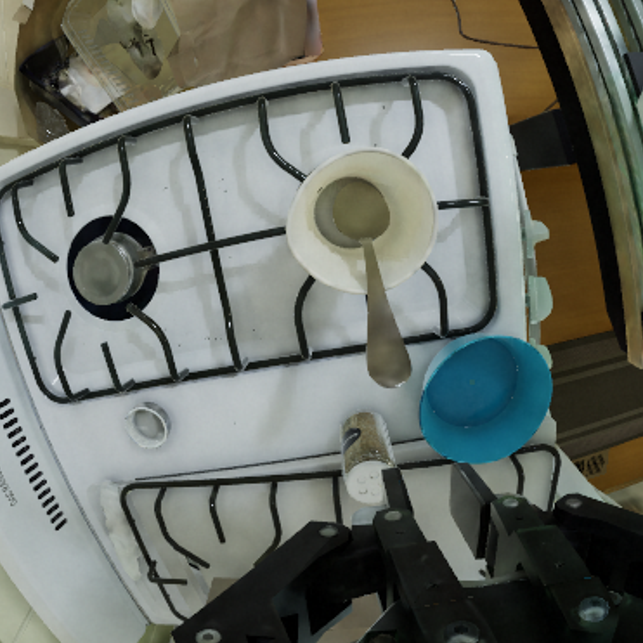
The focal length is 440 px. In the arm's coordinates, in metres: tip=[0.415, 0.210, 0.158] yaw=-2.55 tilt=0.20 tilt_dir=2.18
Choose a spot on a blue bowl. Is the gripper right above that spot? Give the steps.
Blue bowl: at (475, 368)
Going straight down, the gripper lands at: (373, 338)
Offset right in the picture ~ 0.096 m
Offset up in the picture ~ -0.040 m
Picture right, in the arm's axes = (cos(yaw), sin(yaw)) = (cos(-2.55), sin(-2.55)) = (-0.830, -0.558)
Picture up, in the arm's axes = (-sin(yaw), cos(yaw)) = (0.558, -0.830)
Move = offset right * picture right + offset up * picture up = 0.096 * (-0.830, -0.558) + (-0.040) * (0.558, -0.830) = (-0.102, -0.020) m
Goal = tip + move = (0.415, 0.210) + (-0.102, -0.020) = (0.313, 0.190) m
Distance to move = sqrt((-0.102)**2 + (-0.020)**2) = 0.104 m
Lined up (within 0.02 m)? 0.104 >= 0.02, so no
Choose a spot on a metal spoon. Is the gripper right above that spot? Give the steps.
Metal spoon: at (382, 356)
Going straight down, the gripper lands at: (373, 338)
Offset right in the picture ~ -0.007 m (measured in the arm's xy plane; from this camera angle, the point appears right of the landing spot)
Offset up in the picture ~ 0.029 m (measured in the arm's xy plane; from this camera angle, the point appears below the landing spot)
Picture right, in the arm's axes = (cos(yaw), sin(yaw)) = (cos(-2.55), sin(-2.55)) = (-0.830, -0.558)
Picture up, in the arm's axes = (-sin(yaw), cos(yaw)) = (0.558, -0.830)
Move = offset right * picture right + offset up * picture up = -0.007 * (-0.830, -0.558) + 0.029 * (0.558, -0.830) = (0.022, -0.020) m
Goal = tip + move = (0.415, 0.210) + (0.022, -0.020) = (0.437, 0.190) m
Distance to move = sqrt(0.022**2 + (-0.020)**2) = 0.030 m
Lined up (within 0.02 m)? 0.030 >= 0.02, so no
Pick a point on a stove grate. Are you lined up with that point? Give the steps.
Stove grate: at (387, 78)
Going straight down, the gripper lands at: (373, 338)
Offset right in the picture ~ 0.022 m
Offset up in the picture ~ 0.213 m
Picture right, in the arm's axes = (cos(yaw), sin(yaw)) = (cos(-2.55), sin(-2.55)) = (-0.830, -0.558)
Picture up, in the arm's axes = (-sin(yaw), cos(yaw)) = (0.558, -0.830)
Move = offset right * picture right + offset up * picture up = 0.022 * (-0.830, -0.558) + 0.213 * (0.558, -0.830) = (0.101, -0.189) m
Goal = tip + move = (0.415, 0.210) + (0.101, -0.189) = (0.516, 0.021) m
Distance to move = sqrt(0.101**2 + (-0.189)**2) = 0.214 m
Lined up (within 0.02 m)? 0.214 >= 0.02, so no
